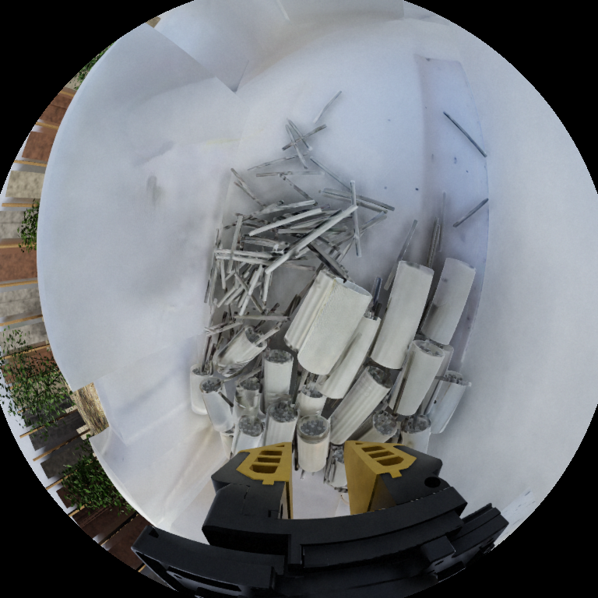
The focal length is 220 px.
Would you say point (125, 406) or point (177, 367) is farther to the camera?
point (177, 367)

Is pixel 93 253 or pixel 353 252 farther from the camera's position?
pixel 353 252

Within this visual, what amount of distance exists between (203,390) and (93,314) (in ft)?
0.32

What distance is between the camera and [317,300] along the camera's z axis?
0.12 metres

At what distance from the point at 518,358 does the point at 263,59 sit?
0.978 feet

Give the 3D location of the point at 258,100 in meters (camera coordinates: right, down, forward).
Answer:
(-0.034, -0.166, 0.127)

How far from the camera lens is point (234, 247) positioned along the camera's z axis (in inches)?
4.84

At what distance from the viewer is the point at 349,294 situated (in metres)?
0.09

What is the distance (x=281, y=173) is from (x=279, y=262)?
0.237 ft

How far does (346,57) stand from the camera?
9.7cm

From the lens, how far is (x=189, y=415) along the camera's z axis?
16.2cm

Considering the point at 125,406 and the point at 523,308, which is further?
the point at 125,406

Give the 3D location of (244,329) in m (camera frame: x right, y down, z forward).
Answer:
(-0.036, 0.020, 0.139)

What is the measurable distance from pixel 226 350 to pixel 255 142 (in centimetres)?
15.6

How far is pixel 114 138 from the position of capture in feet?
0.18

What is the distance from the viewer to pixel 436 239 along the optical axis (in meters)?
0.11

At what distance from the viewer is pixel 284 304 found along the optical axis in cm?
14.5
